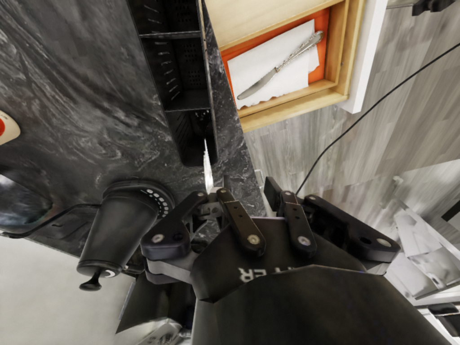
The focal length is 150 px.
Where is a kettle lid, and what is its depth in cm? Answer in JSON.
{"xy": [90, 267], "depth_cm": 29.1}
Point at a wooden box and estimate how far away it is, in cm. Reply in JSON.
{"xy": [334, 24], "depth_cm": 31.2}
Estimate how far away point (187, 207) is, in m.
0.101
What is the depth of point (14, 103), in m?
0.275
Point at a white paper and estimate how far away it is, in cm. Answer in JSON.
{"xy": [289, 77], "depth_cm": 38.8}
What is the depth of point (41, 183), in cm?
40.1
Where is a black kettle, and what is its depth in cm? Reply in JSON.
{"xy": [121, 223], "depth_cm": 34.3}
